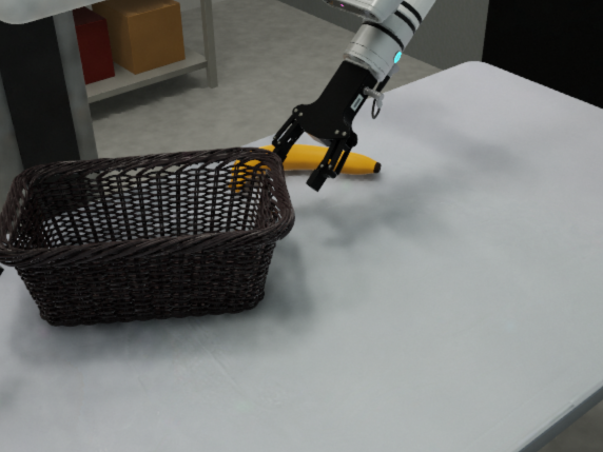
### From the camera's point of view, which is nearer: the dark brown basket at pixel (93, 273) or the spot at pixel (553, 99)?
The dark brown basket at pixel (93, 273)

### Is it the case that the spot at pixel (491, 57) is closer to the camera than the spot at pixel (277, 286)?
Nope

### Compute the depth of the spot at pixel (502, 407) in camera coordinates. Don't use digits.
Seventy-one centimetres

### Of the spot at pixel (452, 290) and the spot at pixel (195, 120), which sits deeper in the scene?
The spot at pixel (195, 120)

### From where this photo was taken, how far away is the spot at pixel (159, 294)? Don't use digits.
Eighty centimetres

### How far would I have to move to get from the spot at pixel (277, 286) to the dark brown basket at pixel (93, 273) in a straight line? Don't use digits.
Twenty centimetres

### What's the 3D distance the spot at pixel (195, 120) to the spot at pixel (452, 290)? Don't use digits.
Two hundred ten centimetres

